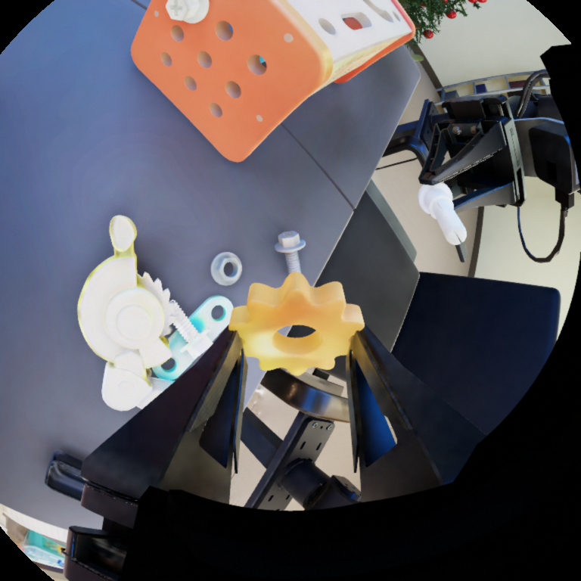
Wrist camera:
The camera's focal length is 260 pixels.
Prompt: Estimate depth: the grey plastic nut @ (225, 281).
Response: I'd say 0.248 m.

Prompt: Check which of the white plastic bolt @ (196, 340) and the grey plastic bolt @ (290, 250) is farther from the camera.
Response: The grey plastic bolt sits farther back.

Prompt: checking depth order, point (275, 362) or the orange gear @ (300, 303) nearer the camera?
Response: The orange gear @ (300, 303) is closer.

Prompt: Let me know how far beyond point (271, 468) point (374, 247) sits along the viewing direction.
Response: 0.298 m.

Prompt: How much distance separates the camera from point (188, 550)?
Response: I'd estimate 0.013 m.

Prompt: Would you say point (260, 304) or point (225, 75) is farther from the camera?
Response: Farther: point (225, 75)

